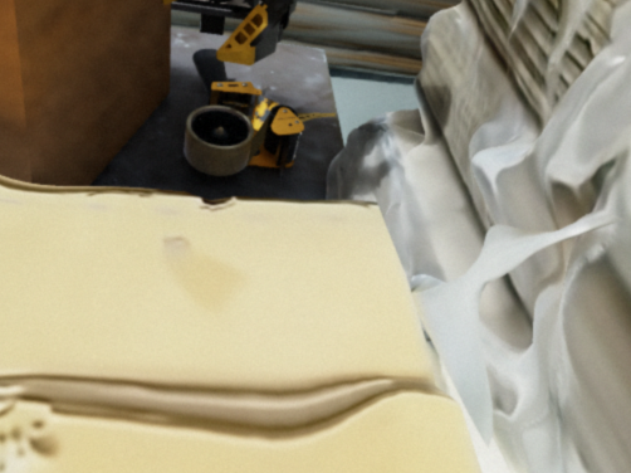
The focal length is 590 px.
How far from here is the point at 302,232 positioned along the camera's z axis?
50.0cm

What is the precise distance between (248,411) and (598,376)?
0.23 m

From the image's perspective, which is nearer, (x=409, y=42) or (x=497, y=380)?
(x=497, y=380)

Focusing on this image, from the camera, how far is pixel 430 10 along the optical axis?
2.17m

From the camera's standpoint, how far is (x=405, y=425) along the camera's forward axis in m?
0.36

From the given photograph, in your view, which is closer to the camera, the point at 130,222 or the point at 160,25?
the point at 130,222

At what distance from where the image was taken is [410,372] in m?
0.41

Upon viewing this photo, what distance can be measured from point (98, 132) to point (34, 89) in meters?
0.17

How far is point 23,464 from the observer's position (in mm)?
320

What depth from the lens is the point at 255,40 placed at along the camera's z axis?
568 millimetres

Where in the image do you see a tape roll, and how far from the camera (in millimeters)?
(226, 164), 755 millimeters

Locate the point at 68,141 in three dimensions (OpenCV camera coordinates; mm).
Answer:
(-262, -100, 617)

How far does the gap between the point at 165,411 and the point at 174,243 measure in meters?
0.15

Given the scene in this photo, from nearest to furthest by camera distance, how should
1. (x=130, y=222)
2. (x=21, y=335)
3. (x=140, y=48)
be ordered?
(x=21, y=335) → (x=130, y=222) → (x=140, y=48)

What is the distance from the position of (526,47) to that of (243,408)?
1.363 feet

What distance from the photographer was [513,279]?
545 mm

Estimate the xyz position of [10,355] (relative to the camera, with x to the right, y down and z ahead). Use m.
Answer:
(-0.194, 0.076, 0.368)

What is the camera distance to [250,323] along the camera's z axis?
427 millimetres
